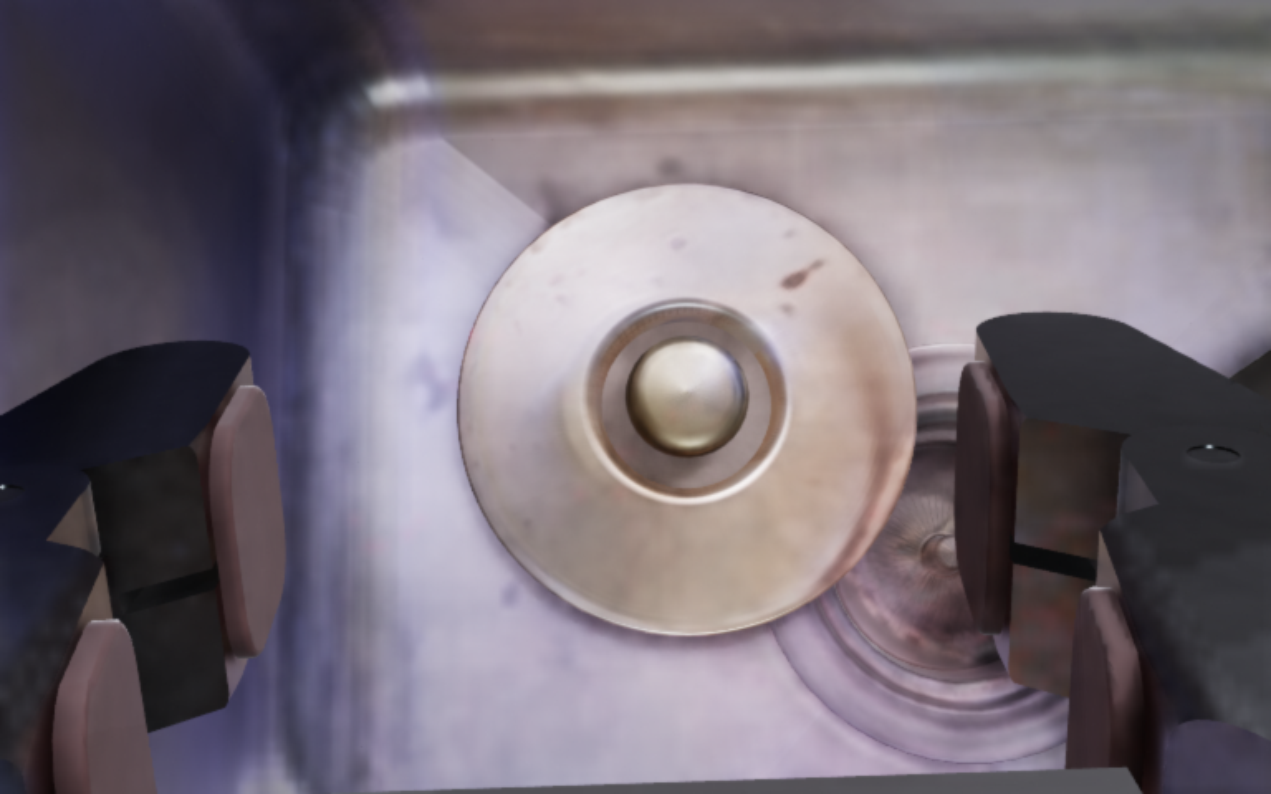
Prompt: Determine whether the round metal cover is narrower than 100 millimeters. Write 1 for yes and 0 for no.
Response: 0

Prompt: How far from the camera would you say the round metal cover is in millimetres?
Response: 396 millimeters.

